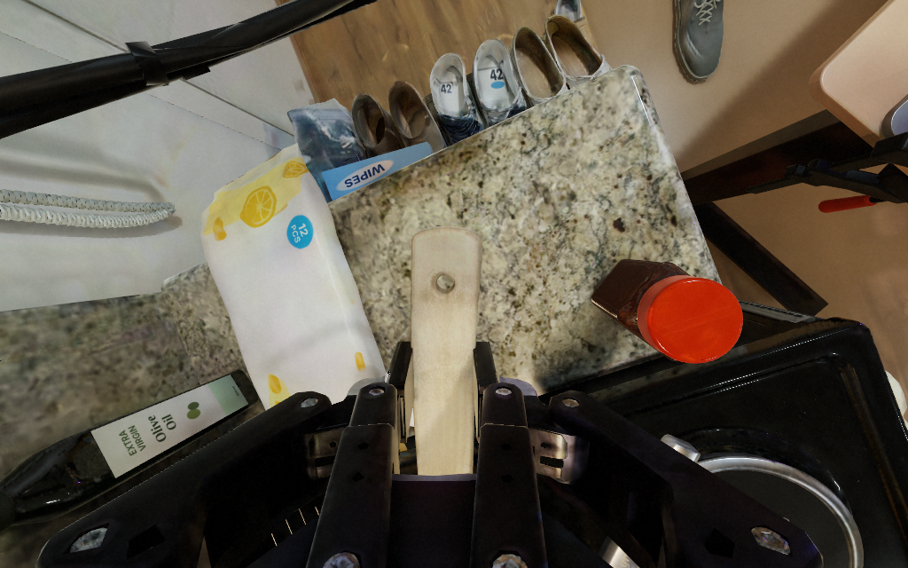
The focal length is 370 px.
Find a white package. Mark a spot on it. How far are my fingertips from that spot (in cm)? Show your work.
Where the fingertips would meet: at (443, 364), depth ≈ 15.8 cm
White package: at (282, 347), depth ≈ 38.2 cm
Forward = object depth - fingertip depth = 38.2 - 15.8 = 22.4 cm
Right of the fingertips ≈ -17.2 cm
Down from the fingertips ≈ 3.1 cm
Total distance = √(forward² + right² + down²) = √(22.4² + (-17.2)² + 3.1²) = 28.4 cm
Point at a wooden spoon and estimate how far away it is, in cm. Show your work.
Position in the image: (442, 448)
Edge pixels: (413, 350), (472, 351)
Size in pixels = √((472 - 413)² + (351 - 350)²) = 59 px
Actual size ≈ 2.3 cm
Depth = focal length · actual size / size in pixels = 370 · 2.3 / 59 = 14.4 cm
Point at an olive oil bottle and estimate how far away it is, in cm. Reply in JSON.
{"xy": [62, 463], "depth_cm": 27.3}
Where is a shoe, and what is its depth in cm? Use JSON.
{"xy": [494, 87], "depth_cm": 75.3}
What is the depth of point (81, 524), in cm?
6.7
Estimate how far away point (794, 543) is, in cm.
6.4
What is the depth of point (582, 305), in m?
0.388
